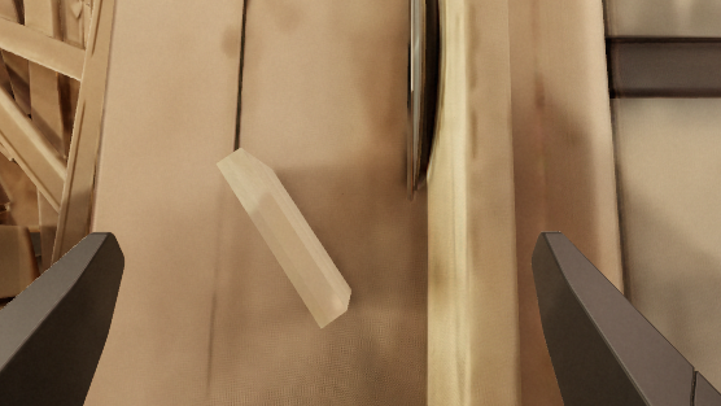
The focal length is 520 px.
- How far in front of the tool tip does the wooden fence strip near column 466, row 62 sit along the gripper's pointing direction, ignoring sideways offset? Answer in a sentence.
- Along the tool axis, the wooden fence strip near column 466, row 62 sits beyond the tool tip by 0.198 m.
- left or right for the wooden fence strip near column 466, row 62
Answer in a sentence.
- To line up with the wooden fence strip near column 466, row 62, the gripper must shift right.
- what sideways move puts the gripper in line with the wooden block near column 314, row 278? Answer in a sentence.
- To line the gripper up with the wooden block, it needs to move 0.017 m left.
